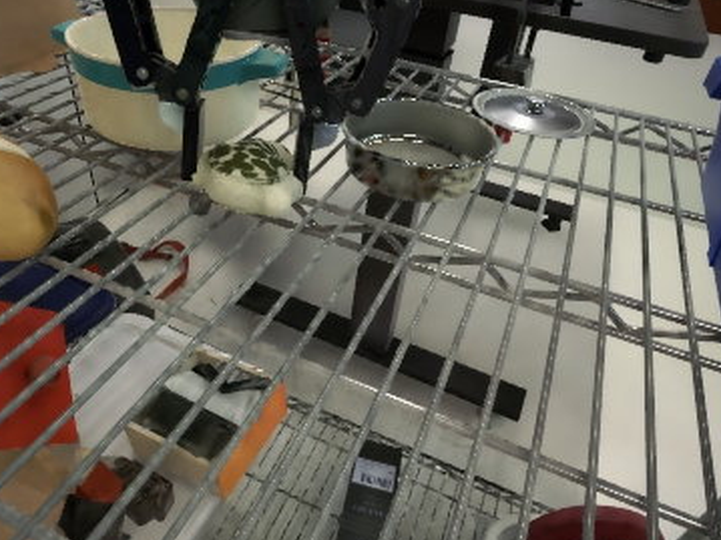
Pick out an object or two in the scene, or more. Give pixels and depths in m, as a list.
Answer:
- silver pot lid [535, 105]: 0.447 m
- silver steel pot [420, 141]: 0.397 m
- spotted turtle toy [235, 169]: 0.258 m

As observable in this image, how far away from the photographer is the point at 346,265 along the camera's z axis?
1416mm

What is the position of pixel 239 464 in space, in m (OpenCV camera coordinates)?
(-0.133, 0.214, 0.598)

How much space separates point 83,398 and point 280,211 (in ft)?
0.380

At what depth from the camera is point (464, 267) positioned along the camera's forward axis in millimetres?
1467

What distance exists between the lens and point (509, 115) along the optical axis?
44.8 cm

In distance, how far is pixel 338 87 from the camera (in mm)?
266

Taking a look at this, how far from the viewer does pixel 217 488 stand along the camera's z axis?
57.9cm

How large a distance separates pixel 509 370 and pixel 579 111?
826mm

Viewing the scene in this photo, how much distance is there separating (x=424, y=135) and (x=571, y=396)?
94.0 centimetres

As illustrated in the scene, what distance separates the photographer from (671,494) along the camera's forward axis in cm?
102.4

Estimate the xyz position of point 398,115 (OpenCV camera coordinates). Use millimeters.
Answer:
(27, -109, 388)

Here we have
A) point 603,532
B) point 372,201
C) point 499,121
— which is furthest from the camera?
point 372,201

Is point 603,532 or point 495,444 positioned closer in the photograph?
point 495,444

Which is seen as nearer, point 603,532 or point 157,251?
point 603,532

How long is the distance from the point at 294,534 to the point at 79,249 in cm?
75.5

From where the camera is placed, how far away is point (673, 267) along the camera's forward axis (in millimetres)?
1576

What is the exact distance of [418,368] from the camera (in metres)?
1.079
